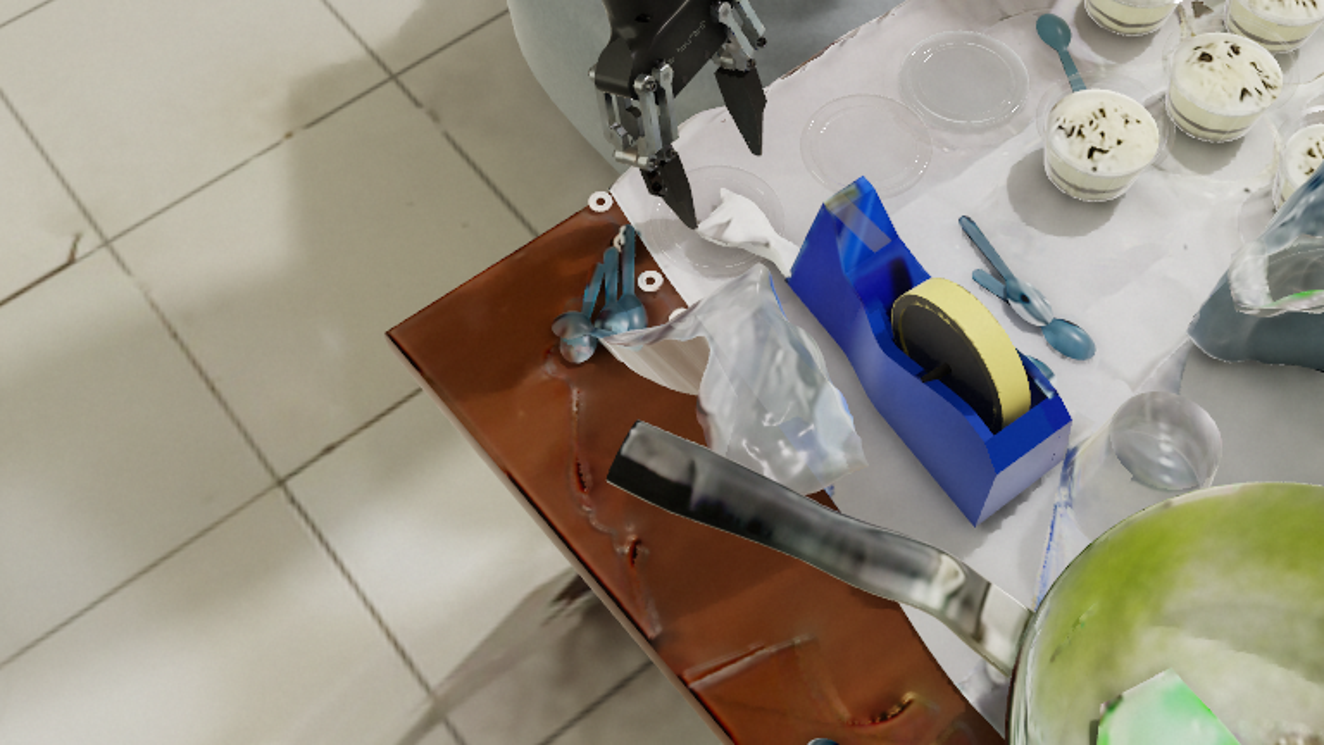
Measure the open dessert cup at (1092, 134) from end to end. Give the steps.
Real span ≈ 7.5 cm
Edge pixels: (1046, 171), (1151, 89)
Span in pixels = √((1151 - 1046)² + (171 - 89)²) = 133 px
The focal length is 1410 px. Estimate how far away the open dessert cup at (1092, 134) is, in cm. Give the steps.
Depth = focal length · real span / span in pixels = 1410 · 7.5 / 133 = 79.5 cm
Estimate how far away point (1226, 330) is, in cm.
75.3
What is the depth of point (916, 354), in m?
0.73
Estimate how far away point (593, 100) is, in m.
1.26
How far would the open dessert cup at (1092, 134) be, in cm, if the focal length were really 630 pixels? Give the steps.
Depth = focal length · real span / span in pixels = 630 · 7.5 / 133 = 35.5 cm
